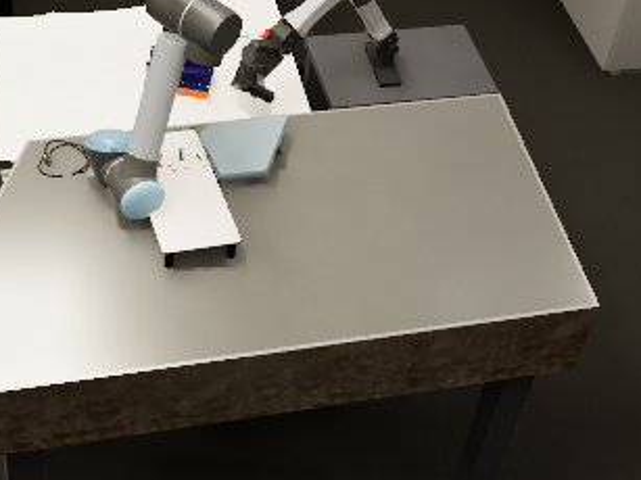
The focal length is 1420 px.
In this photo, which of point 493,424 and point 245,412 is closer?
point 245,412

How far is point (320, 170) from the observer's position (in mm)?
3699

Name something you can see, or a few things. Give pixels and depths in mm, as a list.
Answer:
- large grey slab (314, 245): 3511 mm
- small whiteboard (191, 209): 3475 mm

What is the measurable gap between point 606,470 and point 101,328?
6.281 feet

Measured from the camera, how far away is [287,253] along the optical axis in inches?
137.08

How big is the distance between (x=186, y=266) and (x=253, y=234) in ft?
0.65

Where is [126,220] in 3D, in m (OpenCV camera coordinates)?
(-0.479, -0.049, 3.501)

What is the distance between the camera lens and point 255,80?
4013mm

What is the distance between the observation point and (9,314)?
10.691ft

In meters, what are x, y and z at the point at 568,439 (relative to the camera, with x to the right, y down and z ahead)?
(0.796, 0.639, 4.514)

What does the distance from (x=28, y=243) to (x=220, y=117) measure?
86.9 cm

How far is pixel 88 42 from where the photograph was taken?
4.25 metres

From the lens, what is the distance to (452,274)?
349.4cm

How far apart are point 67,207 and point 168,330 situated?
46.1 centimetres

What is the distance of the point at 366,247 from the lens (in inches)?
138.80

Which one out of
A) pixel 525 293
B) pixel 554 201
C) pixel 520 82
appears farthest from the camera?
pixel 520 82

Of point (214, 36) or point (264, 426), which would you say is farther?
point (264, 426)

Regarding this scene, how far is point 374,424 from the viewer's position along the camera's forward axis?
4.47 m
